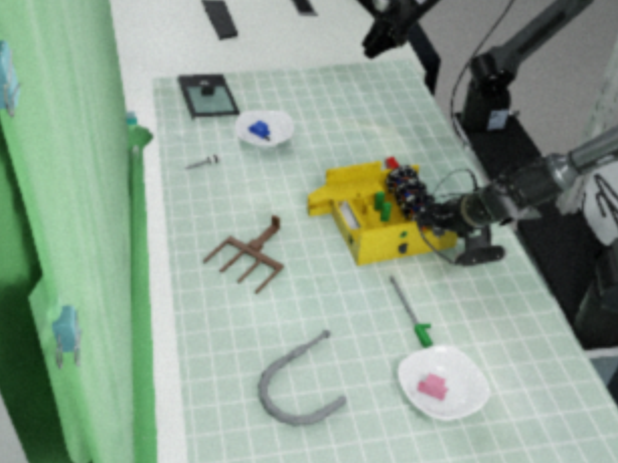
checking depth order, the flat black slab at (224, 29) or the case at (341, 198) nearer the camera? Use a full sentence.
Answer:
Between the flat black slab at (224, 29) and the case at (341, 198), the one closer to the camera is the case.
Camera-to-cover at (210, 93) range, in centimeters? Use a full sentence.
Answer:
In camera coordinates, the cover at (210, 93) has a depth of 170 cm.
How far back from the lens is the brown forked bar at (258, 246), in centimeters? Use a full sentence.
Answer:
The depth at the brown forked bar at (258, 246) is 133 cm.
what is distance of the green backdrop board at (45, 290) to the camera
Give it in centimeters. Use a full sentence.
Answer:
The green backdrop board at (45, 290) is at a depth of 51 cm.
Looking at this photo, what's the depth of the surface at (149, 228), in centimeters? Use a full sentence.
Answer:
The camera sees the surface at (149, 228) at a depth of 137 cm.
